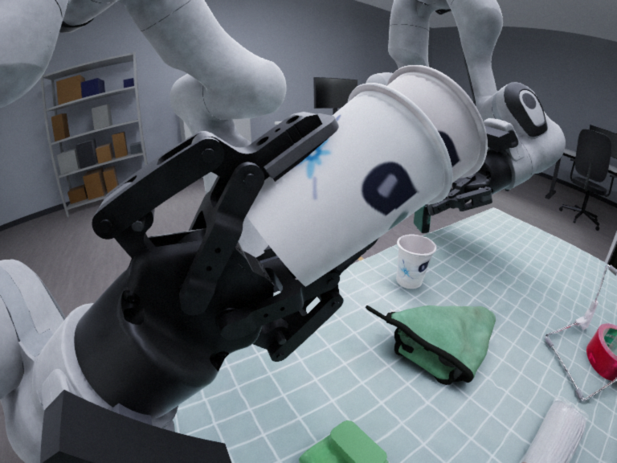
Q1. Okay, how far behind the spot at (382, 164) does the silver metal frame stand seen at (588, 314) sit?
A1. 20.9 centimeters

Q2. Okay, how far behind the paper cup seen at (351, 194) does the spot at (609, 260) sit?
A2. 51.8 centimeters

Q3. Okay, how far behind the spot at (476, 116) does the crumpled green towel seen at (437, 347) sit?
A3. 20.9 centimeters

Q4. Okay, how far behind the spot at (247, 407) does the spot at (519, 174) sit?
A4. 8.8 centimeters

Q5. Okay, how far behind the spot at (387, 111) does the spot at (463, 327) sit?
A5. 23.2 centimeters

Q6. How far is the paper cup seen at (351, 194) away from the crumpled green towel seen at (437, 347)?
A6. 30.8 centimeters

